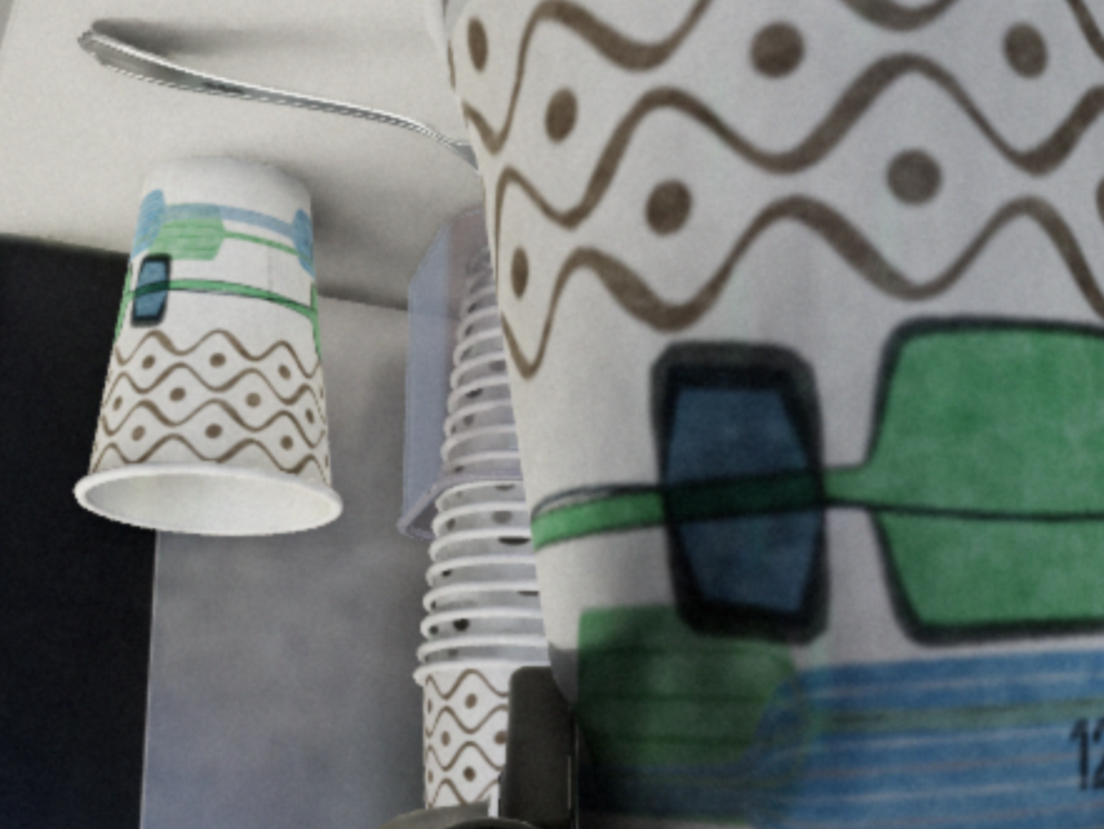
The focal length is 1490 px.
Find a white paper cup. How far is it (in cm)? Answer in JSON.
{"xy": [171, 386], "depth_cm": 47.8}
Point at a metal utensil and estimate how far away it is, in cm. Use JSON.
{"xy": [173, 78], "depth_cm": 43.5}
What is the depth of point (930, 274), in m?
0.134
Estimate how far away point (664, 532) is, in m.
0.139
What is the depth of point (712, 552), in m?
0.137
